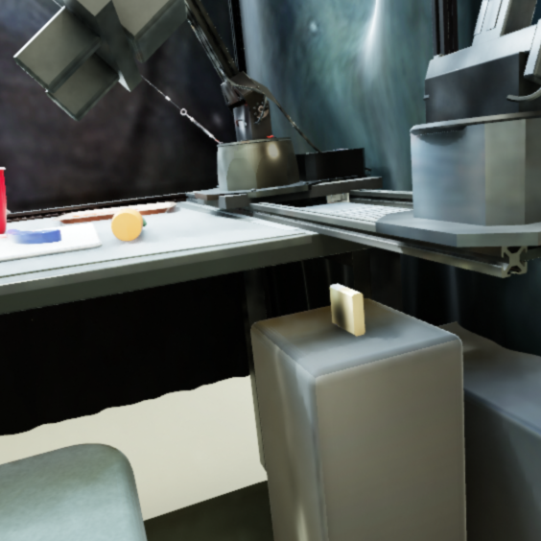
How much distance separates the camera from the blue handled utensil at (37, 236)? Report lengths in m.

About 0.614 m.

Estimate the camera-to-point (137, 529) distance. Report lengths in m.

0.379 m from the camera.

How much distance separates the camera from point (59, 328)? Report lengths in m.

Point (59, 328) sits about 1.213 m away.

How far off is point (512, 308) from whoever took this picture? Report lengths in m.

Close to 0.588 m.

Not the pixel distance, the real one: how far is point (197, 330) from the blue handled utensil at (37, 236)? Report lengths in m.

They're about 0.751 m apart.

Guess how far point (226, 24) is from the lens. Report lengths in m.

Its depth is about 1.214 m.

